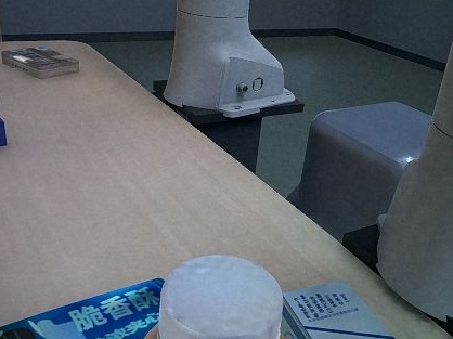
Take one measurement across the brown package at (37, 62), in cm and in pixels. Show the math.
Physical size ≈ 13.7 cm
Edge pixels: (2, 62), (78, 62)
Size in pixels = 78 - 2 = 76 px
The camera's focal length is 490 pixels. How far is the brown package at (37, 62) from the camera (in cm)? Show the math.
Depth = focal length × physical size / size in pixels = 490 × 13.7 / 76 = 88.3 cm
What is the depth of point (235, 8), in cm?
71.0
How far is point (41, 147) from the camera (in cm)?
59.8
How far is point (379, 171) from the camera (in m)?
0.65
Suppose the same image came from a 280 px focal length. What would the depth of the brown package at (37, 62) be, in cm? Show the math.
Depth = focal length × physical size / size in pixels = 280 × 13.7 / 76 = 50.5 cm
